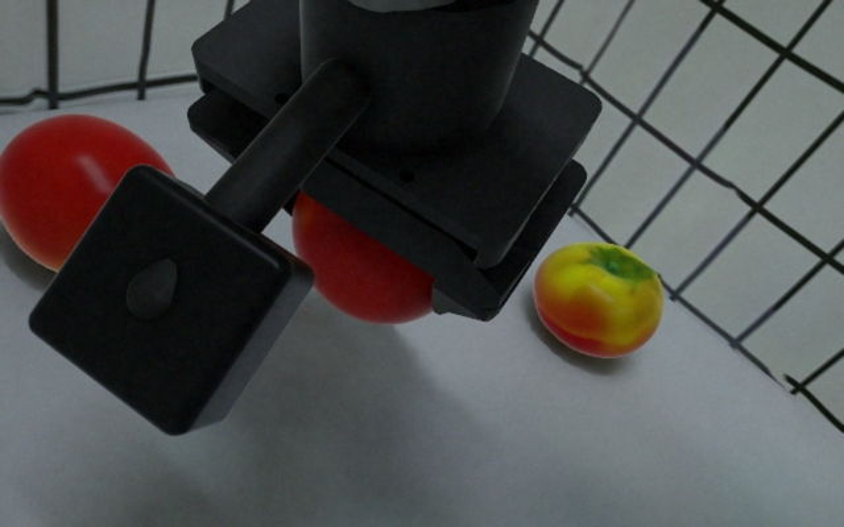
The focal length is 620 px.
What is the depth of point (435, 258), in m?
0.172
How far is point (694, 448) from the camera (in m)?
0.345
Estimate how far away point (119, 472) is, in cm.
21.1
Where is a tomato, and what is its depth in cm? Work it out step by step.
Pixel: (583, 277)
Endpoints: (534, 300), (663, 300)
Apparent span = 663 - 534 = 129 px
Real span ≈ 7.3 cm
Distance from the camera = focal length · real span / apparent span = 620 · 7.3 / 129 = 35.1 cm
